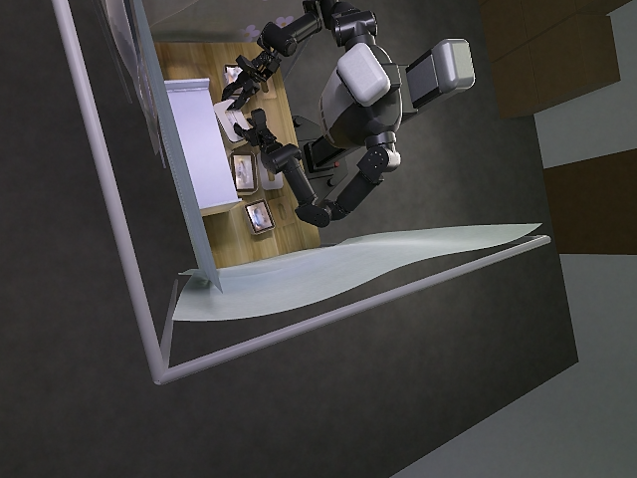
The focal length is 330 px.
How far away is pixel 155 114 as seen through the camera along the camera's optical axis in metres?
1.357

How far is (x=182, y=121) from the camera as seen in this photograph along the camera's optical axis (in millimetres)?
1107

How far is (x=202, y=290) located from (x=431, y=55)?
987 millimetres

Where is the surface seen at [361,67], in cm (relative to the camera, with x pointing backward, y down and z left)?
(-94.2, -48.7, -12.3)

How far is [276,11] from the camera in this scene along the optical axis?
4.859ft

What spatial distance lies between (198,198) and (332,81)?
24.38 inches

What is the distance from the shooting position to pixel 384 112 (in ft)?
3.581

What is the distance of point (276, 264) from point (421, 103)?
0.740 meters

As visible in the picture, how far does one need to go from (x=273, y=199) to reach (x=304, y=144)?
26.66 inches

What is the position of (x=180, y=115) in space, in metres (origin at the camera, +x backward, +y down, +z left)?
(-1.105, -0.412, 0.459)

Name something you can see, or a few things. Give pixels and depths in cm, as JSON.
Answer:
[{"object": "tissue box", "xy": [256, 222], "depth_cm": 147.0}]

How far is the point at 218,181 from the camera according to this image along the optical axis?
3.758 feet

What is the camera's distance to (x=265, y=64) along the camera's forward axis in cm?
128.0

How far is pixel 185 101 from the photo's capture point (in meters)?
1.113

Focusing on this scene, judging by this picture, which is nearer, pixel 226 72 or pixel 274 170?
pixel 274 170

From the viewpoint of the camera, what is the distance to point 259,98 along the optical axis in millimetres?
1554

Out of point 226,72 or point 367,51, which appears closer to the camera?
point 367,51

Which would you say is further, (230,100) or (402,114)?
(230,100)
